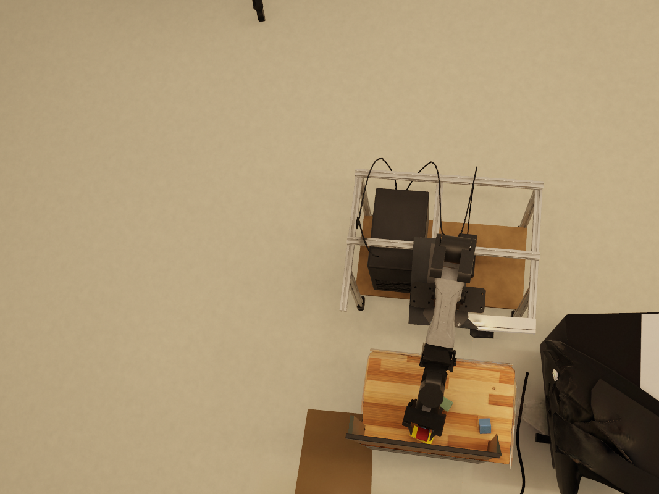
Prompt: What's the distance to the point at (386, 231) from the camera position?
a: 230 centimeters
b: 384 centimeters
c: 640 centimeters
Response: a

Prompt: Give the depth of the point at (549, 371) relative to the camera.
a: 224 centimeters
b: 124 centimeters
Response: a

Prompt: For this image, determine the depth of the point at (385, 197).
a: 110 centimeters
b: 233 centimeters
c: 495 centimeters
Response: b

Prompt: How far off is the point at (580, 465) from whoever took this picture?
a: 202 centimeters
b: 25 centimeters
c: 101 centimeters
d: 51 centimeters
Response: a

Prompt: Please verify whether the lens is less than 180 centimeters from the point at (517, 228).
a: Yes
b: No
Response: b

